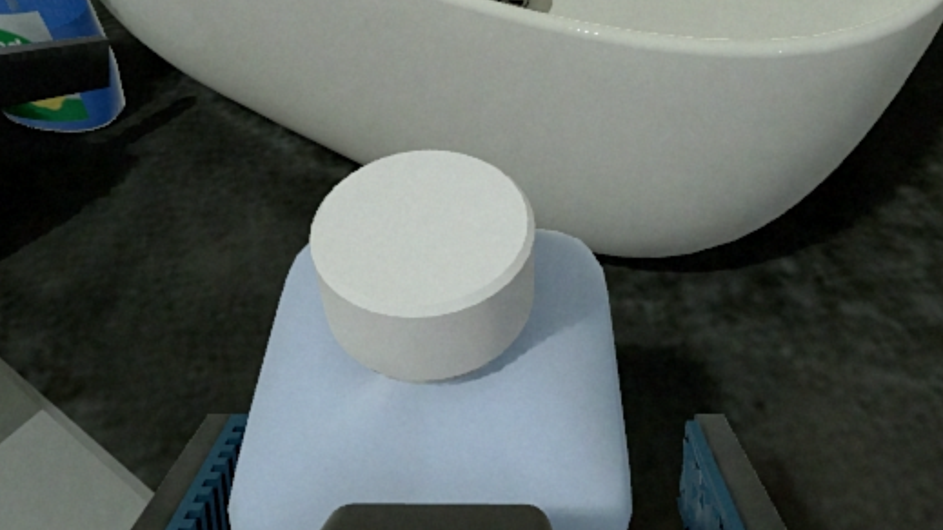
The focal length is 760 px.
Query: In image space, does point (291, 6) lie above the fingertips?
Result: yes
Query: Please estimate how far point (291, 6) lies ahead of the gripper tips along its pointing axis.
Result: 13.5 centimeters
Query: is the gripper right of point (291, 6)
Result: yes
